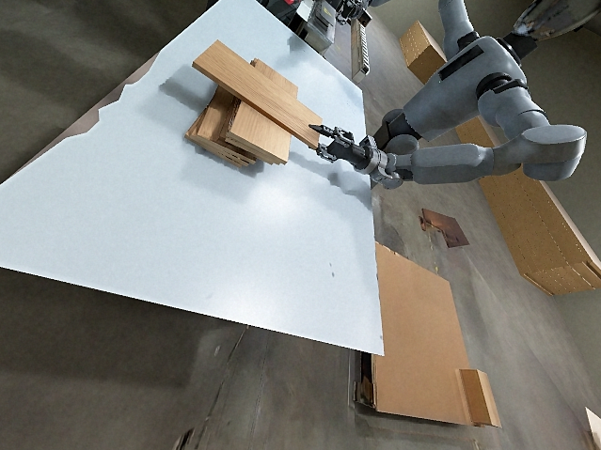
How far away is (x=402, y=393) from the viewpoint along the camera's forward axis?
4.764ft

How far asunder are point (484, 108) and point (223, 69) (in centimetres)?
80.3

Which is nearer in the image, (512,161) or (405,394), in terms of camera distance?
(512,161)

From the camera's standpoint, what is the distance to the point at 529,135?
508 mm

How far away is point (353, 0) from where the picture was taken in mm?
740

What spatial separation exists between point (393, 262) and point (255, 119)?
176.3 cm

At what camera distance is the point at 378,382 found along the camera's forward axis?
4.547ft

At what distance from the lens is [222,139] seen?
18.69 inches

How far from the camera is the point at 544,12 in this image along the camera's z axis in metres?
0.67

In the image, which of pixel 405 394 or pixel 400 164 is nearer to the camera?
pixel 400 164

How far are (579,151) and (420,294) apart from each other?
170.3 centimetres

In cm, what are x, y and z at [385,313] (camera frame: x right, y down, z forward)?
(57.5, 58.4, 164.0)

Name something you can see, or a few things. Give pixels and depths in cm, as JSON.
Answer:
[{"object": "tan board", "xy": [298, 121], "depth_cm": 54.5}]

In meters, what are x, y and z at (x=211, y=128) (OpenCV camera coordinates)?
(-0.185, -0.204, 0.477)

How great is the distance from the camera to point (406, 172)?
2.160 ft

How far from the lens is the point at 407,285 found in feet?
6.29

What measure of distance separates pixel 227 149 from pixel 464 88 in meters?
0.90

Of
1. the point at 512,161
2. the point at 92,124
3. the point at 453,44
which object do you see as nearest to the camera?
the point at 92,124
